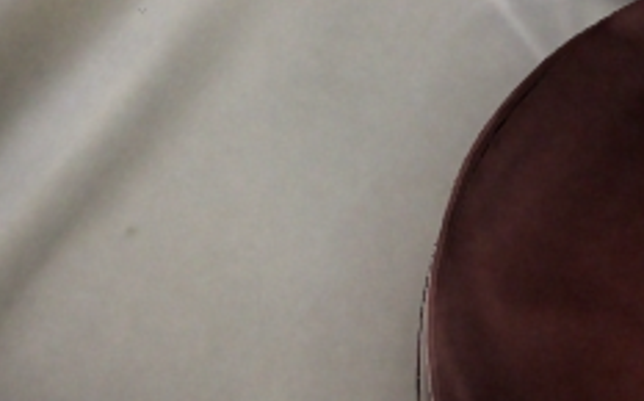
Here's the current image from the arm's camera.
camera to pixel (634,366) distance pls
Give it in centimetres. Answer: 14.2 cm
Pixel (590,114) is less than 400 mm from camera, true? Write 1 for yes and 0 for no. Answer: 1
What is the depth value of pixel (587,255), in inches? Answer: 6.1 in
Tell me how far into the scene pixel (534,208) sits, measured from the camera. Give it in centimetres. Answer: 16.2 cm
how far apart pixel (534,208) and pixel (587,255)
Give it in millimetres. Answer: 19 mm
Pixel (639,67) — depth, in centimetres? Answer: 17.6 cm
